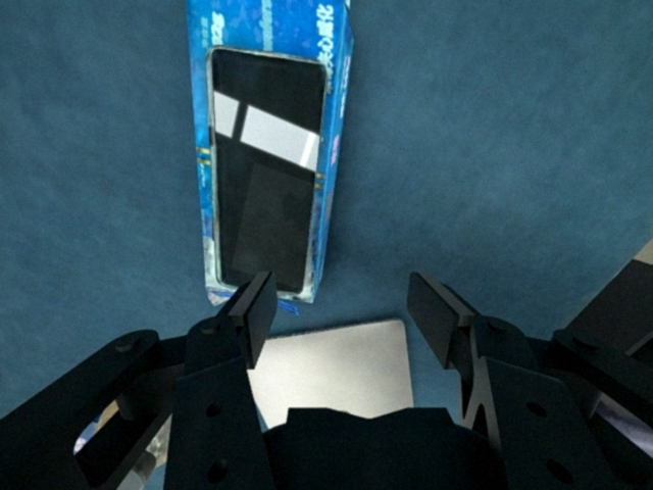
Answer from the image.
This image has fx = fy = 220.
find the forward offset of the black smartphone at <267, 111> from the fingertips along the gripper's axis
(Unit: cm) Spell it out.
six centimetres
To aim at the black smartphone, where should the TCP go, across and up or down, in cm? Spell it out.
left by five centimetres, then up by nine centimetres
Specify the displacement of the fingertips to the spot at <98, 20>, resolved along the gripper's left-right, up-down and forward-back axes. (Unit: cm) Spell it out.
left by eighteen centimetres, then up by seventeen centimetres, then forward by eleven centimetres
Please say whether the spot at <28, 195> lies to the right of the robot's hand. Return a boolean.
false
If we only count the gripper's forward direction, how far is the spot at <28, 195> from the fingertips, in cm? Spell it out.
twelve centimetres
